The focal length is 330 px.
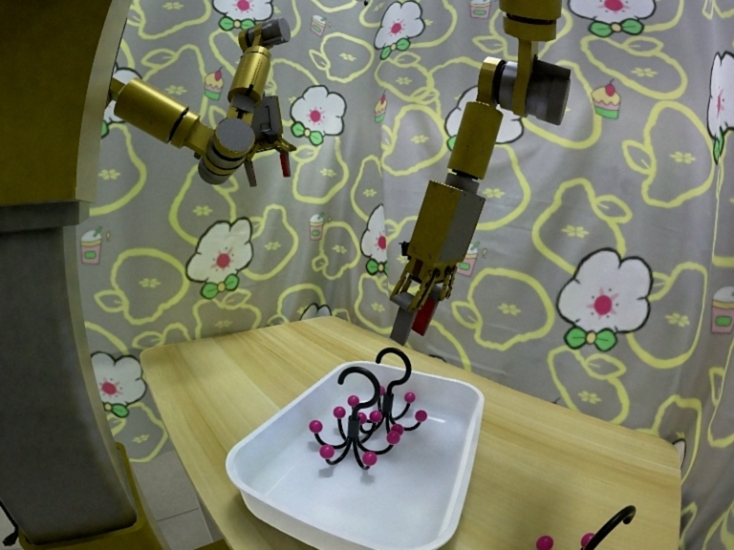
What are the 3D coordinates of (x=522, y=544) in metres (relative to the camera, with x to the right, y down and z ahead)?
(0.176, 0.305, 0.261)

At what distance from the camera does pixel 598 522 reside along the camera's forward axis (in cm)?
26.5

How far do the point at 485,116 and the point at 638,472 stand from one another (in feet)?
1.874

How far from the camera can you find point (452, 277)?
0.449 metres

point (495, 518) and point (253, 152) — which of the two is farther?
point (253, 152)

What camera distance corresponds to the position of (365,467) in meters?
0.383

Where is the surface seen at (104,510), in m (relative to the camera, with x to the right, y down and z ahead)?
(-0.220, 0.197, 0.167)

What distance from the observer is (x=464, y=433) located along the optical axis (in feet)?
1.536

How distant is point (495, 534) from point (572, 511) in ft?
0.385

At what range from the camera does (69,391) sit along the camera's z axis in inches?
6.02

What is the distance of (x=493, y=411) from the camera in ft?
1.818

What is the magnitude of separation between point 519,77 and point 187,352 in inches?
31.57

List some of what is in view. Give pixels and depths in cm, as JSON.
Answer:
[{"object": "black hook", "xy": [352, 420], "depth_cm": 41.5}]

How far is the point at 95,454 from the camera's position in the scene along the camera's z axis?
0.545 ft

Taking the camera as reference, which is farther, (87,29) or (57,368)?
(57,368)

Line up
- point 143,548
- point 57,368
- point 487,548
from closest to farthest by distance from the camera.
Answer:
point 57,368, point 143,548, point 487,548

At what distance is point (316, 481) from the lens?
36.7 centimetres
